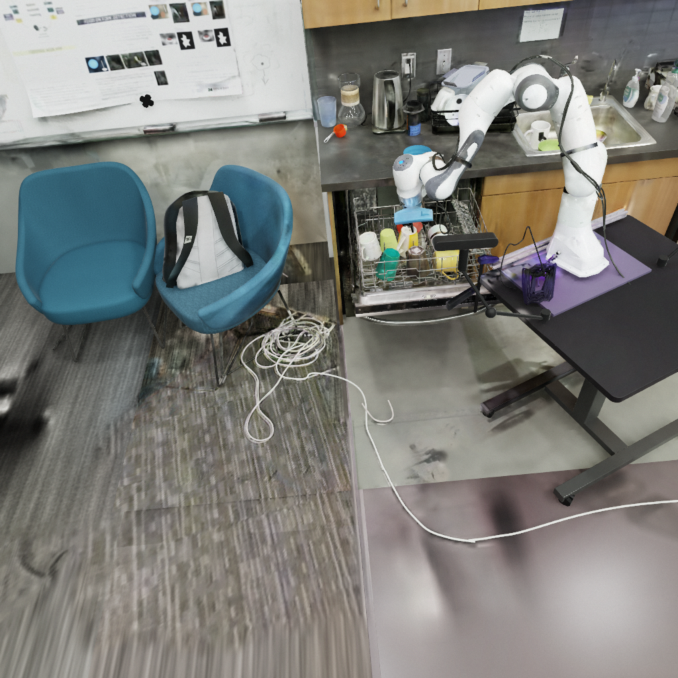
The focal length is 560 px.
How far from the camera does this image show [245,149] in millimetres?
3031

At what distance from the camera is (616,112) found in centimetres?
259.5

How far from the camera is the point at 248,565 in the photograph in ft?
6.993

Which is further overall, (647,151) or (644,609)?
(647,151)

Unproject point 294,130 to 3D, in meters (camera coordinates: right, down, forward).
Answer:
(-0.234, -1.108, 2.970)

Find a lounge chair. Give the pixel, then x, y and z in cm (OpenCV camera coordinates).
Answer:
(261,226), at (-36.8, -53.9, 266.7)

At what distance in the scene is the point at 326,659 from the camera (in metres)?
1.891

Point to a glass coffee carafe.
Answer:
[354, 118]

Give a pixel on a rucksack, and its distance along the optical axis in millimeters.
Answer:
(211,234), 2546 millimeters

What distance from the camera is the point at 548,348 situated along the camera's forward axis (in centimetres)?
275.7

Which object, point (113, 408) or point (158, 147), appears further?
point (158, 147)

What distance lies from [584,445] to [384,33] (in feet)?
6.605

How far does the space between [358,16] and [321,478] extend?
1.860 m

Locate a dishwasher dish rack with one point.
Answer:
[359,253]

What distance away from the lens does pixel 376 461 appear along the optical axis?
2.394 metres

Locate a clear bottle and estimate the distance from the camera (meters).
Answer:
(667, 89), 2.393 meters

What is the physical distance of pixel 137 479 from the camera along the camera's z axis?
2.423 m

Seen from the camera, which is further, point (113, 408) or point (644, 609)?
point (113, 408)

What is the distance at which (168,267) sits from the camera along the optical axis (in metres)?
2.594

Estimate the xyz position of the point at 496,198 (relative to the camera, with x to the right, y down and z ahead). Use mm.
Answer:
(700, -621, 2476)

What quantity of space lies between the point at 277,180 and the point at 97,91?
0.991 m

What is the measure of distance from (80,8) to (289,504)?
2.359 m
